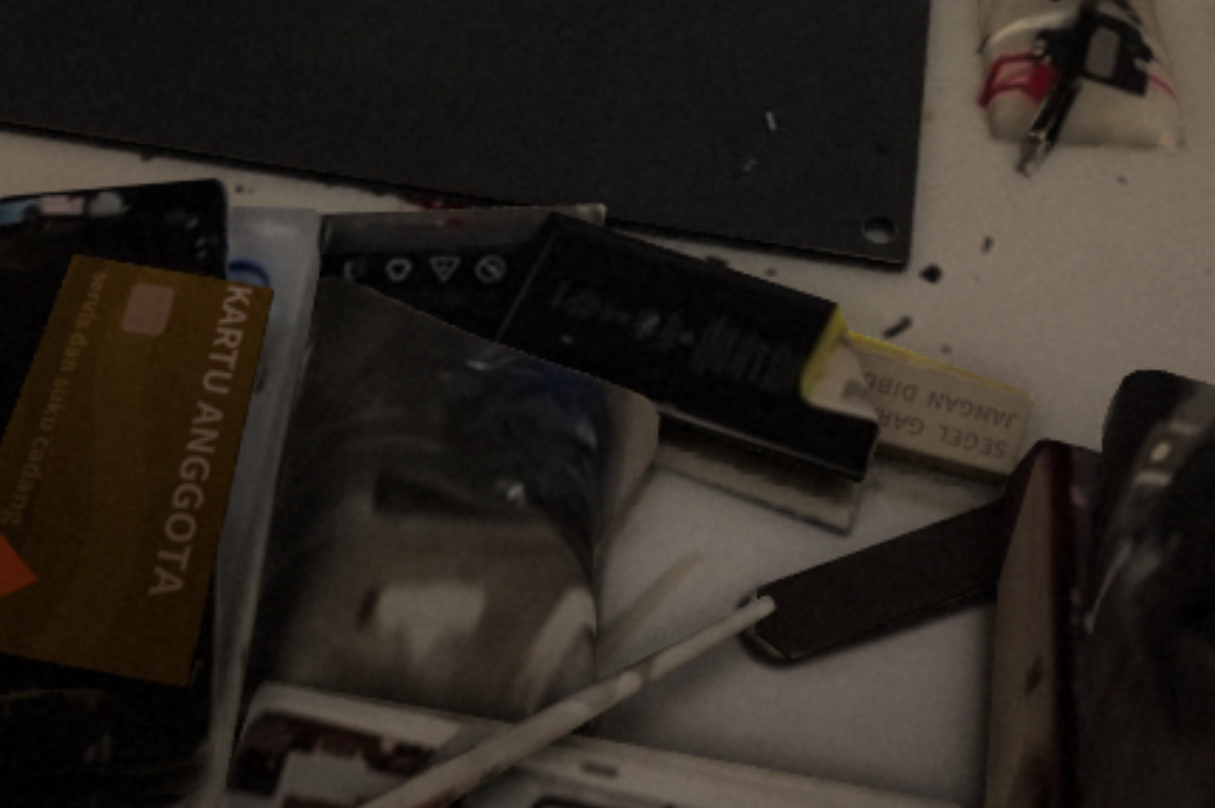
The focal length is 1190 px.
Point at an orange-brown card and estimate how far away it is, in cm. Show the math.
Position in the image: (137, 419)
Edge pixels: (57, 663), (144, 266)
Size in the image = sqrt((144 - 57)^2 + (663 - 266)^2) = 406 px
Actual size: about 9.2 cm
Depth = focal length * actual size / size in the image = 1190 * 9.2 / 406 = 27.0 cm
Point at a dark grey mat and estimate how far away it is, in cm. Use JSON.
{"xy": [535, 69], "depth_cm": 36.8}
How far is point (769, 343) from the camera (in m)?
0.301
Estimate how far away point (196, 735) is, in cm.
23.1
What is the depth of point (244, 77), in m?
0.376
